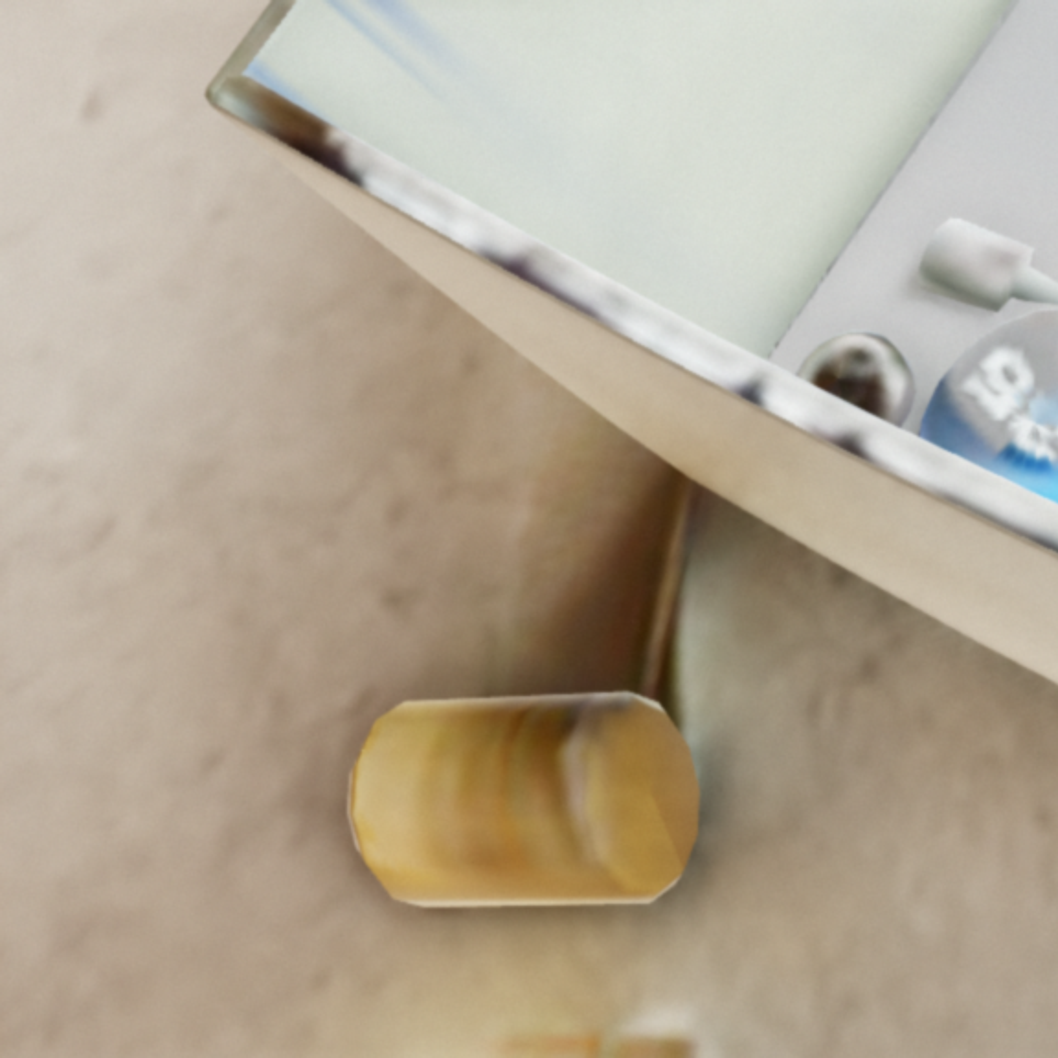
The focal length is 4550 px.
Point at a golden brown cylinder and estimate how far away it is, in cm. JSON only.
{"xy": [421, 829], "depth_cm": 56.3}
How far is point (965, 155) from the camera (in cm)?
58.7
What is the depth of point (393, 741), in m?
0.569
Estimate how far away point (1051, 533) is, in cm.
43.1
